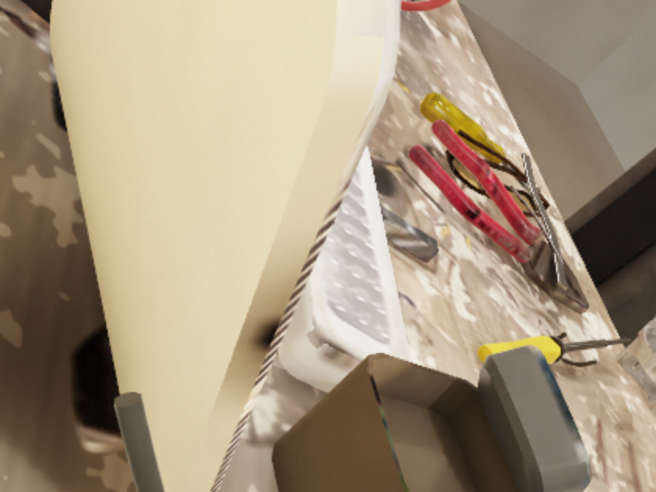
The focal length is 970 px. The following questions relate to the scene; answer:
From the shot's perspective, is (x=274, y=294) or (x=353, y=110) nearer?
(x=353, y=110)

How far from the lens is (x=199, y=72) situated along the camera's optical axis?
12.00 inches

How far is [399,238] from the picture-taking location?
0.741m

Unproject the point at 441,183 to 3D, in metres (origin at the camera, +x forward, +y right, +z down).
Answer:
(0.859, 0.097, -0.052)

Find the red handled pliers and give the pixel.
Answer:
[544, 277]

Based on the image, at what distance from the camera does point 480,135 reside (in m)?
0.960

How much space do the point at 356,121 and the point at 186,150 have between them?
12.7 cm

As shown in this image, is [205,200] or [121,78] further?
[121,78]

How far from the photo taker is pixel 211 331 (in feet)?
0.954

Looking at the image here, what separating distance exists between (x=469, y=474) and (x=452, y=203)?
0.392 metres

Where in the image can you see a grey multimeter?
(539, 442)

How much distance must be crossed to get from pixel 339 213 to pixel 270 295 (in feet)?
1.294

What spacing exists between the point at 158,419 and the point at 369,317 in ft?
0.752

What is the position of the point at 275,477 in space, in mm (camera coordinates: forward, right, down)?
(487, -27, 118)

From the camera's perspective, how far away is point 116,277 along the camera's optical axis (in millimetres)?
448

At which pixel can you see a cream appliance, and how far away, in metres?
[278,100], 0.228 metres

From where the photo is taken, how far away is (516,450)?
46.8 centimetres

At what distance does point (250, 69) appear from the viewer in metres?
0.251

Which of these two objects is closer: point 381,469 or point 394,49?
point 394,49

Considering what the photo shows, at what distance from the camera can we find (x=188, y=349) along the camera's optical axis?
321mm
